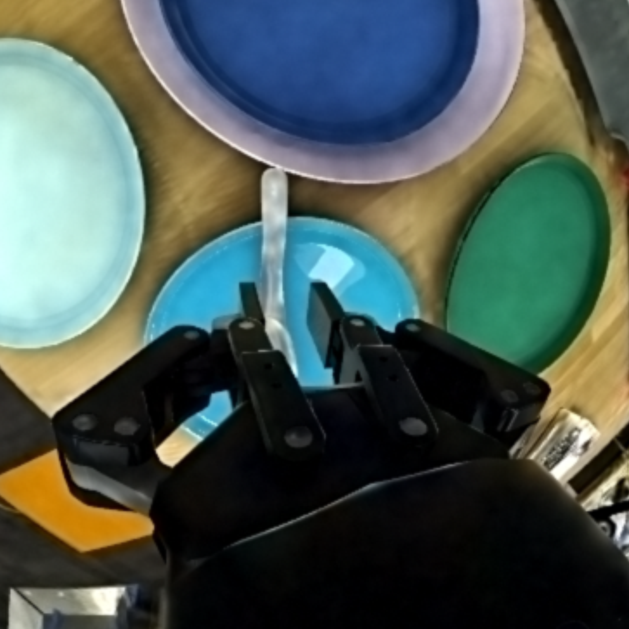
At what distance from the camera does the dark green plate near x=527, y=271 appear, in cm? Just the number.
27.7
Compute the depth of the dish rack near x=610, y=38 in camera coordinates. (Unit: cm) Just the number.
19.6
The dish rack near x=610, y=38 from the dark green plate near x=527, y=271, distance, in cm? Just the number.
20.2
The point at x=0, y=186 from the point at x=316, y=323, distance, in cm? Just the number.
19.1
